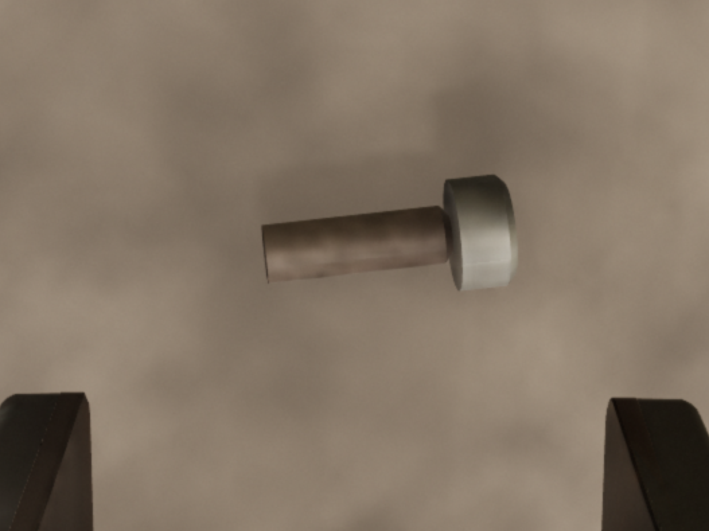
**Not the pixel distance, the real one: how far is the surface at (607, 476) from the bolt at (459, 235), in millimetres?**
Somewhere around 54 millimetres.

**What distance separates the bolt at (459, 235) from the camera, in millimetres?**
202 millimetres or so.

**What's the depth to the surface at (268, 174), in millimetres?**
It's about 211 millimetres away.

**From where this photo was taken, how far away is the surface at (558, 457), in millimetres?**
About 220 millimetres from the camera.

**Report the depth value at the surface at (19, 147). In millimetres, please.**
About 207 millimetres from the camera.

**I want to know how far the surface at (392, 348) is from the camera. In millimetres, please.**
Somewhere near 216 millimetres.

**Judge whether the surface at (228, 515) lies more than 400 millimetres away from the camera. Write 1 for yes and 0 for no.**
0

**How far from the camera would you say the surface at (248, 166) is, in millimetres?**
It's about 210 millimetres away.

